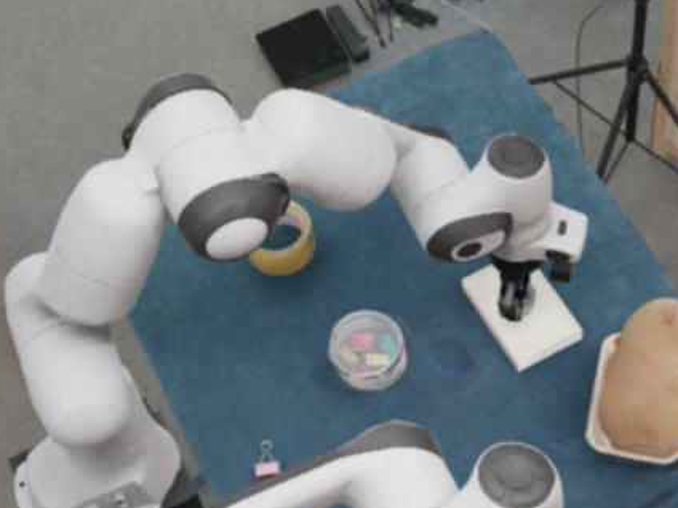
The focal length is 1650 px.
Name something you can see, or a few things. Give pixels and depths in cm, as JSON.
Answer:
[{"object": "black case", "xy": [315, 50], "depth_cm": 348.1}, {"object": "power pack", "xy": [336, 16], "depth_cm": 353.9}, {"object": "yellow tape roll", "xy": [264, 261], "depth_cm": 233.4}, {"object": "light stand", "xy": [634, 75], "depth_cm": 297.1}]

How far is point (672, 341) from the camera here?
2105 millimetres

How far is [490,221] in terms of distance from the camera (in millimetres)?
1970

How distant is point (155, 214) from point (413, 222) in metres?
0.40

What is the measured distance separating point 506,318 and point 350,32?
1403mm

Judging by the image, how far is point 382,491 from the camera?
151.0 centimetres

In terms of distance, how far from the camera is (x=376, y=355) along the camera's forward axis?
2.26 meters

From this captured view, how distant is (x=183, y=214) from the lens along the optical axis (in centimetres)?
167.9

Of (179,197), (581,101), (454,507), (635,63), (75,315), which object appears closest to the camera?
(454,507)

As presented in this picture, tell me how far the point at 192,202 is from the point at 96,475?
0.56m

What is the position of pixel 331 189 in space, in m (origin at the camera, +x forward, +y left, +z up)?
(1.771, 0.008, 0.070)

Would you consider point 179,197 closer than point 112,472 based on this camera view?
Yes

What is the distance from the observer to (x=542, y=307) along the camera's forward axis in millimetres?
2259

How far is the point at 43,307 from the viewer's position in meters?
1.86

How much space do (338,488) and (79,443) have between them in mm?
448

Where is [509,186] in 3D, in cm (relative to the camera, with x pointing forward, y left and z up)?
(195.0, -20.1, 8.0)

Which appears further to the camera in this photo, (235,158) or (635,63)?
(635,63)

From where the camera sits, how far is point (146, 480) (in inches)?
83.14
